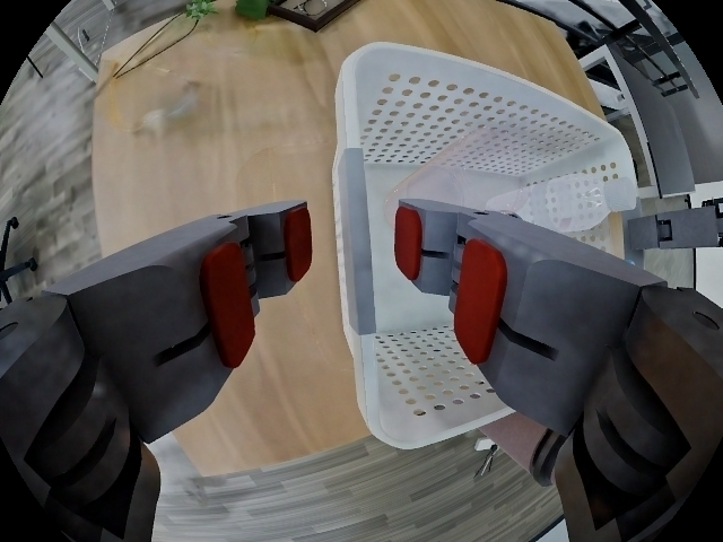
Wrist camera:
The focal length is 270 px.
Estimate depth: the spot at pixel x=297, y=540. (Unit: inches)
42.6 in
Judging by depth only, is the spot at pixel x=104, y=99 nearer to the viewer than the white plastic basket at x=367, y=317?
no
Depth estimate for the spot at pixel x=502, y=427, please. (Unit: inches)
15.4 in
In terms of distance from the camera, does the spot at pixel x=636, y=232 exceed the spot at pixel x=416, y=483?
no
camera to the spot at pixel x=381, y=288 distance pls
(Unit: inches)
13.7 in
